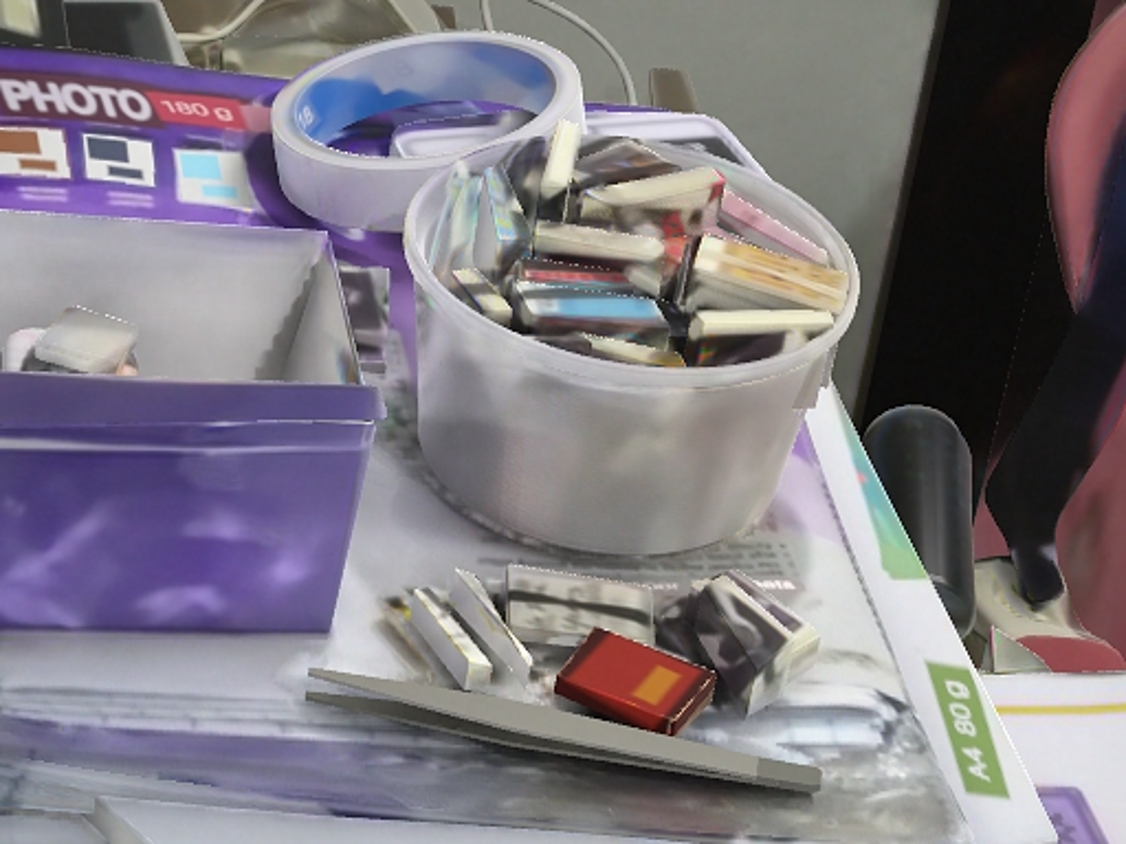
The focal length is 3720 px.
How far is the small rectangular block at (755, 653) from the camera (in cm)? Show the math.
Real span ≈ 3.4 cm
Opposite edges: (711, 580), (782, 696)
Span in the image = √((782 - 711)² + (696 - 580)²) = 136 px
Depth = focal length × real span / span in the image = 3720 × 3.4 / 136 = 93.0 cm
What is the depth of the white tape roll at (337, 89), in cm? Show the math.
Real span ≈ 9.0 cm
Opposite edges: (281, 189), (547, 46)
Span in the image = √((547 - 281)² + (189 - 46)²) = 302 px
Depth = focal length × real span / span in the image = 3720 × 9.0 / 302 = 110.9 cm
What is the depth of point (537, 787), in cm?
85.4
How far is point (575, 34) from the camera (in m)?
2.194
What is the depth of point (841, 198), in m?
2.289
